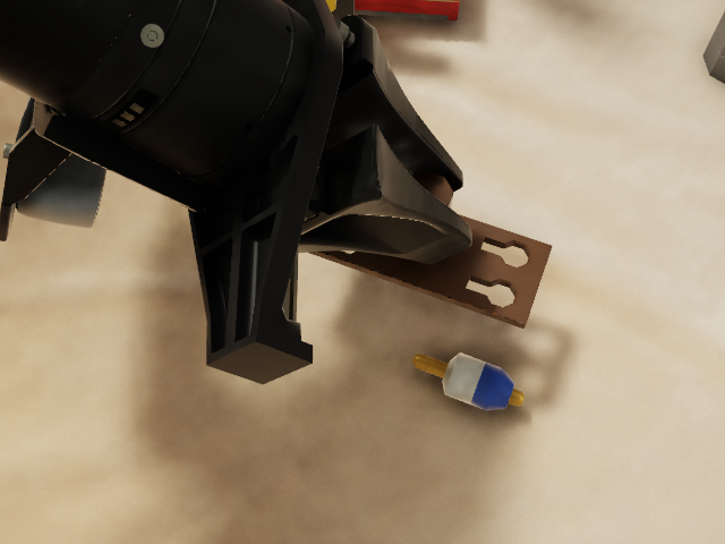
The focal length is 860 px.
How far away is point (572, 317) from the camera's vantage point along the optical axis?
0.35 meters

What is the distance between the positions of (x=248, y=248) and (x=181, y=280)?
14.2cm

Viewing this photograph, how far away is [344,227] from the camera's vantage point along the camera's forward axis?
0.28 meters

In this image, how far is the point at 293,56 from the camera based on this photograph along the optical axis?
0.754 ft

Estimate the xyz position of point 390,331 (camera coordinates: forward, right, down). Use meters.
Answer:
(0.352, 0.011, 0.024)

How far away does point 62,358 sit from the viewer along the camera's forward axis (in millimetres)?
345

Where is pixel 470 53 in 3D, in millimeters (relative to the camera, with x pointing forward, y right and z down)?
(425, 53, -107)

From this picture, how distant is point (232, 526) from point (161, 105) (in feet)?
0.54

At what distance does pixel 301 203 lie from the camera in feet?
0.73

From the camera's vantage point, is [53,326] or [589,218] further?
[589,218]

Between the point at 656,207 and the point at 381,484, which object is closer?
the point at 381,484

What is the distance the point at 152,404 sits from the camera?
1.101 feet

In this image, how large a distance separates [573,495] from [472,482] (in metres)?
0.04

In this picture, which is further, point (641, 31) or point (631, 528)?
point (641, 31)

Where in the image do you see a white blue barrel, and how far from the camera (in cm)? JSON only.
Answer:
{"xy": [491, 392], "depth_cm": 32.3}

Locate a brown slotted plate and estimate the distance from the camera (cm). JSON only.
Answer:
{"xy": [429, 280], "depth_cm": 31.9}

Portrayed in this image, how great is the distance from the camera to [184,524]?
0.31 metres

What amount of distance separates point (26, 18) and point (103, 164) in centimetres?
4.7

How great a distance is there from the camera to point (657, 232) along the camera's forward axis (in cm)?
37.5
